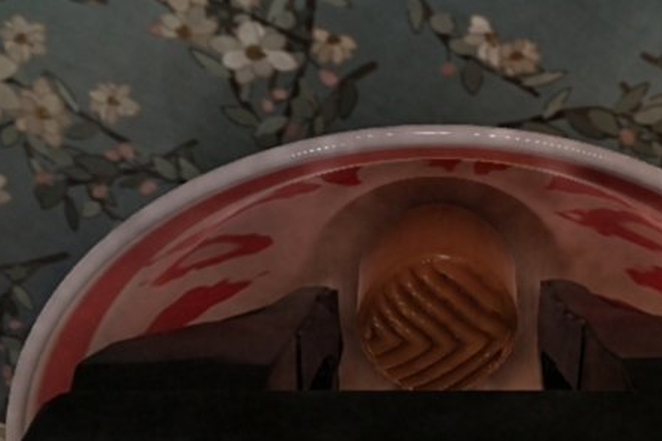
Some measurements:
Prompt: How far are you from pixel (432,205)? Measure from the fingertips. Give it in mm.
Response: About 20 mm

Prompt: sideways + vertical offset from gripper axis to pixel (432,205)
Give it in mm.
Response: Left: 1 mm / up: 16 mm

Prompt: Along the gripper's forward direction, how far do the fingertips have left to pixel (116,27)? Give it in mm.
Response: About 11 mm

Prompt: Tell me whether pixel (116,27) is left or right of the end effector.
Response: Left

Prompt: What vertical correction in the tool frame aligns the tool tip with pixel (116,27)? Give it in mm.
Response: Up: 48 mm

